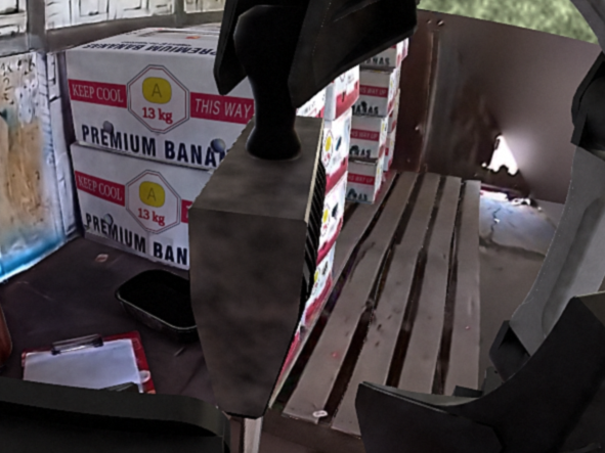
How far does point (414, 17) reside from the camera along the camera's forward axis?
0.648 ft

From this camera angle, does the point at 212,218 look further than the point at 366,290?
No

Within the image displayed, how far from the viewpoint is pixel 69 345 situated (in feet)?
2.491

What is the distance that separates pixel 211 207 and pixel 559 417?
120 mm

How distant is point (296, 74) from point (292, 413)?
1246 millimetres

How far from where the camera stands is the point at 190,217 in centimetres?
15.3

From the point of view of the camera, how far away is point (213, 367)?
0.608 ft

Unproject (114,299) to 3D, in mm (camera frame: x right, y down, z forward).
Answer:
(-382, 158, 928)

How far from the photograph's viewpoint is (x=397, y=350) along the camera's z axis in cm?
153.7

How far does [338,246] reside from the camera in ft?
7.036

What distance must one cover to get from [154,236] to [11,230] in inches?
12.78

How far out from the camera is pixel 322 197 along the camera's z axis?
0.756 ft

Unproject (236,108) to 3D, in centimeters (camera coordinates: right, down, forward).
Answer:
(-11.8, -21.4, 84.6)

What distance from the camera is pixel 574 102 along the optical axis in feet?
1.228

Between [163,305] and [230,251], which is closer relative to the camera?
[230,251]

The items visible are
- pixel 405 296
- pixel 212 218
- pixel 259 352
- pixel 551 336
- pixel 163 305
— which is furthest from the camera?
pixel 405 296

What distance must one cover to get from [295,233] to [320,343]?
4.770 ft

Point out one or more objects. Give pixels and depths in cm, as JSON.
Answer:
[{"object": "stamp", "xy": [283, 179], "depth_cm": 17.6}]
